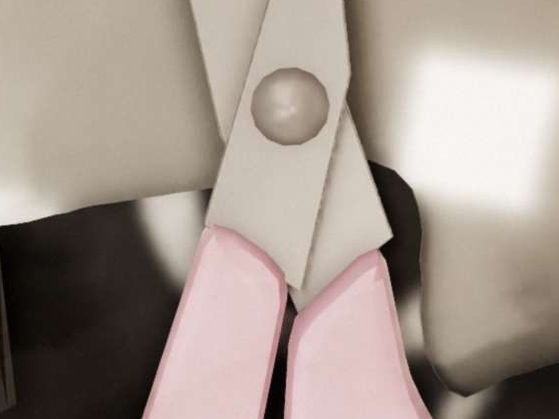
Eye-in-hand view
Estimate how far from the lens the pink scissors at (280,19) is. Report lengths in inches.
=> 3.1 in
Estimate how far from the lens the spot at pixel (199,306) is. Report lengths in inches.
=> 3.3 in
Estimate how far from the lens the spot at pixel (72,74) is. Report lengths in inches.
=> 3.7 in
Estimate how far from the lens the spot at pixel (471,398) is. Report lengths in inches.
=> 3.8 in
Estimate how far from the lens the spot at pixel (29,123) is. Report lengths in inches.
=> 3.7 in
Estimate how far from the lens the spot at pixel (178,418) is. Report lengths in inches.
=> 3.4 in
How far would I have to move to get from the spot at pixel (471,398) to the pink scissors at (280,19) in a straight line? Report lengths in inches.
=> 1.8 in
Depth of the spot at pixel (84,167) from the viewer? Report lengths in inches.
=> 3.8 in
